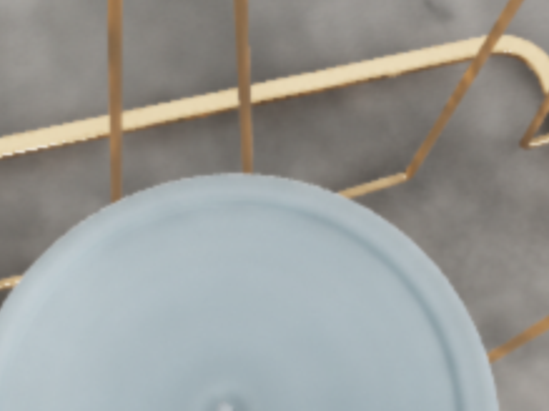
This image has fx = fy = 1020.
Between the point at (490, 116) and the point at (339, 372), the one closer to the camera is the point at (339, 372).
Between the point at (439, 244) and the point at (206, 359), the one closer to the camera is the point at (206, 359).
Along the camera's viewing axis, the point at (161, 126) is 11.2 inches out.
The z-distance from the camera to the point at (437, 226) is 10.9 inches.
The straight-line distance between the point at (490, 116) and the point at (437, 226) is 1.5 inches.
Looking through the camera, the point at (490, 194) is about 11.1 inches away.
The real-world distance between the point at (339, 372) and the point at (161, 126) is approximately 7.2 inches.
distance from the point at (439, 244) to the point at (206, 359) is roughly 6.8 inches
